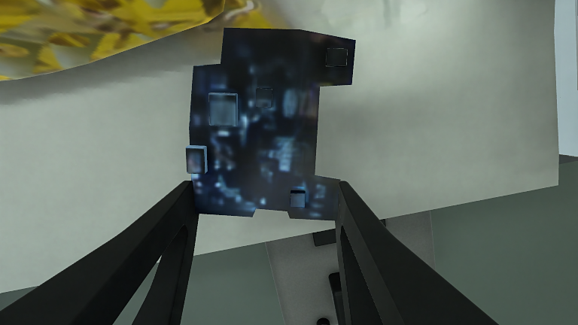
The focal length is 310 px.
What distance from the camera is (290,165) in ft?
0.335

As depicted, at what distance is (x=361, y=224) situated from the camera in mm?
78

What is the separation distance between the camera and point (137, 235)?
0.073m

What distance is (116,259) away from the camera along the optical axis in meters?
0.065

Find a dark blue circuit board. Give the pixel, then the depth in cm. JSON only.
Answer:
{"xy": [271, 141], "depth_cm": 10.0}

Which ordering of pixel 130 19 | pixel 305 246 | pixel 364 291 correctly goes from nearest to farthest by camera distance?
pixel 364 291
pixel 130 19
pixel 305 246

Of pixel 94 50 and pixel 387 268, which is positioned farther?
pixel 94 50

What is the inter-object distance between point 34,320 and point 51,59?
0.372 feet

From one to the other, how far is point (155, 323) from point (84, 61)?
0.109m

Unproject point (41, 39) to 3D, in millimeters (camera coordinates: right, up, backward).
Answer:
(-89, 44, -111)

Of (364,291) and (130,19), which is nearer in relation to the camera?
(364,291)

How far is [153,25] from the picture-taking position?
0.120m

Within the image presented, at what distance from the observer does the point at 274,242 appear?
2.773 ft

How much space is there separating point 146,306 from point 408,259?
0.074 meters

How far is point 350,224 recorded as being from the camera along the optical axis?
8.5 centimetres

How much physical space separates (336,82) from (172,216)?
0.205 ft

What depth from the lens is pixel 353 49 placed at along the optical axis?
9.2 centimetres

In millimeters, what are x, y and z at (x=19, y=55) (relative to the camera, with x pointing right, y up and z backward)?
(-102, 41, -117)
